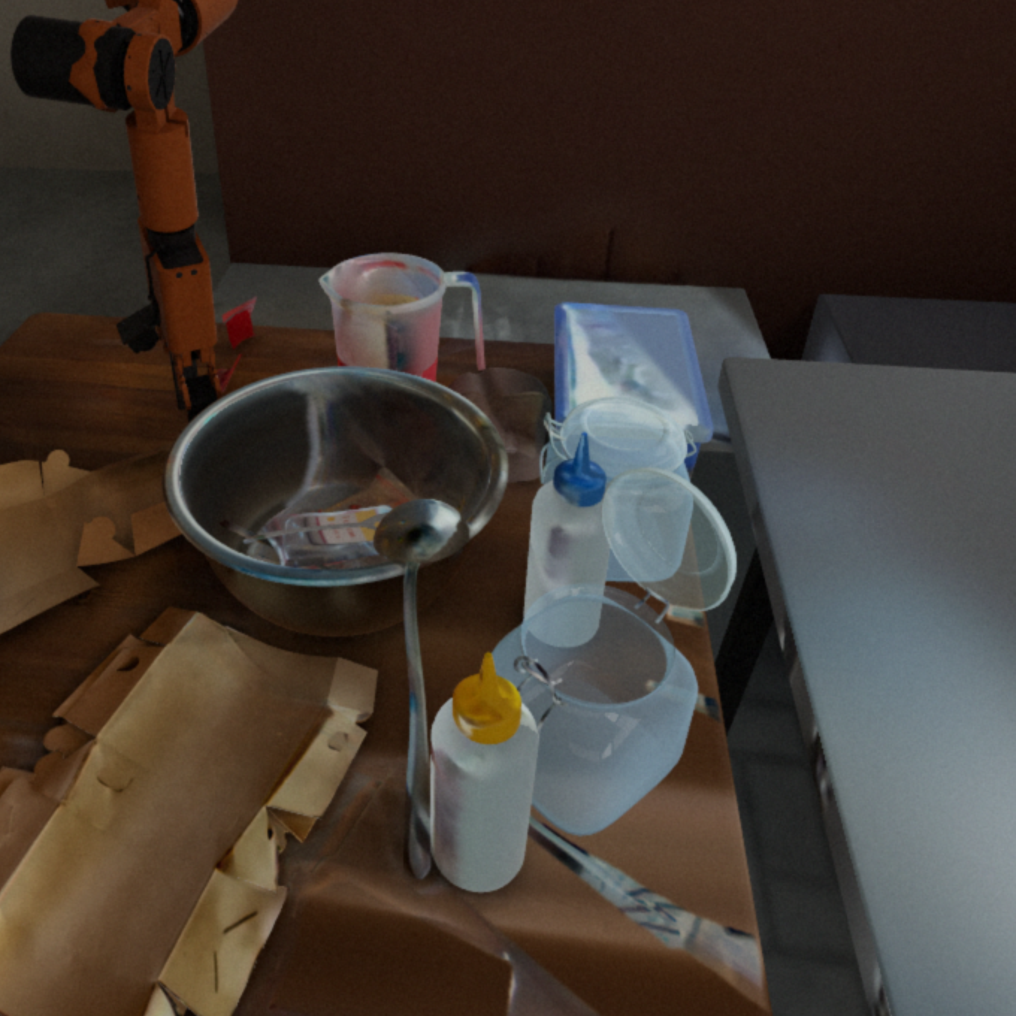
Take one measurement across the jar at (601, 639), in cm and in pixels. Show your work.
Actual size: about 10.7 cm
Opposite edges: (540, 597), (694, 704)
Size in pixels = sqrt((694 - 540)^2 + (704 - 597)^2) = 188 px
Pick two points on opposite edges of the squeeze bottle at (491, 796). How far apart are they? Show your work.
Actual size: about 5.4 cm
Opposite edges: (430, 792), (531, 800)
Size in pixels = sqrt((531 - 430)^2 + (800 - 792)^2) = 101 px
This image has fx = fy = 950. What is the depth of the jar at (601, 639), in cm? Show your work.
Distance = focal length * actual size / size in pixels = 950 * 10.7 / 188 = 54.1 cm
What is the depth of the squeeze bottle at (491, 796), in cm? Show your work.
Distance = focal length * actual size / size in pixels = 950 * 5.4 / 101 = 50.8 cm
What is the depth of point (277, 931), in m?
0.53
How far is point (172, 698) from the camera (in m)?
0.65
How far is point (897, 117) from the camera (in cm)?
137.5
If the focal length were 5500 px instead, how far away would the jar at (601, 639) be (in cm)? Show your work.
Distance = focal length * actual size / size in pixels = 5500 * 10.7 / 188 = 313.0 cm
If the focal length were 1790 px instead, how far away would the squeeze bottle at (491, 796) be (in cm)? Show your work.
Distance = focal length * actual size / size in pixels = 1790 * 5.4 / 101 = 95.7 cm
